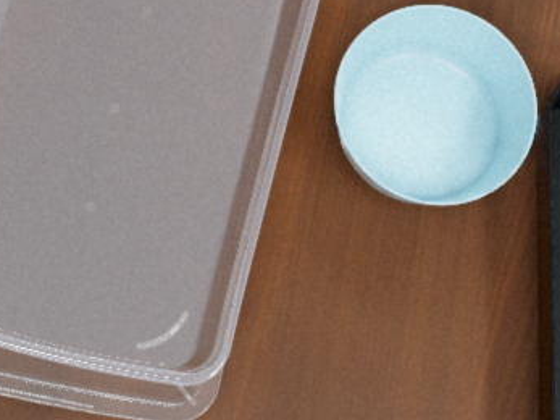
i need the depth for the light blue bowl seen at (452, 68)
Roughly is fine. Maybe 0.81 m.
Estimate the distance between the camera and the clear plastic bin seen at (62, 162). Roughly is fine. 0.75 m.
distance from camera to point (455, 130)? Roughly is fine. It's roughly 0.80 m from the lens.
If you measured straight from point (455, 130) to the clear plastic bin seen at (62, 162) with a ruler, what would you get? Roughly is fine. The distance is about 0.24 m.
